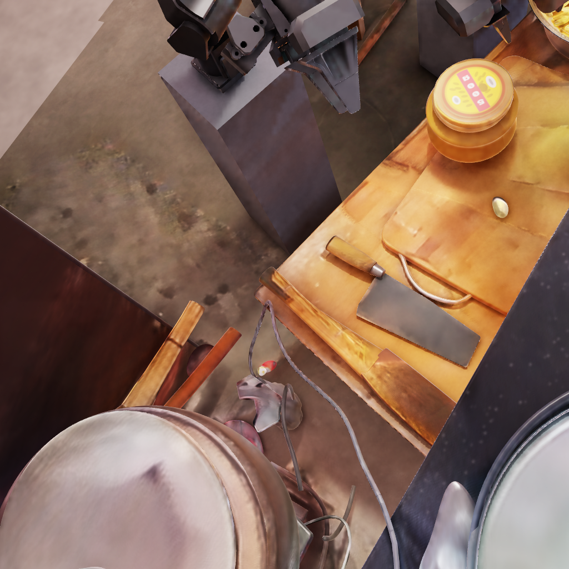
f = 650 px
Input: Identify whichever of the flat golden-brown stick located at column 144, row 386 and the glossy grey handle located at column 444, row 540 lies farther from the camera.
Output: The flat golden-brown stick.
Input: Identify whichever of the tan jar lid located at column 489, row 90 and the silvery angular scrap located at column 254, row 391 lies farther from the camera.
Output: The silvery angular scrap.
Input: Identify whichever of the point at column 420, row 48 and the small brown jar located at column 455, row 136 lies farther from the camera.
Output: The point at column 420, row 48.
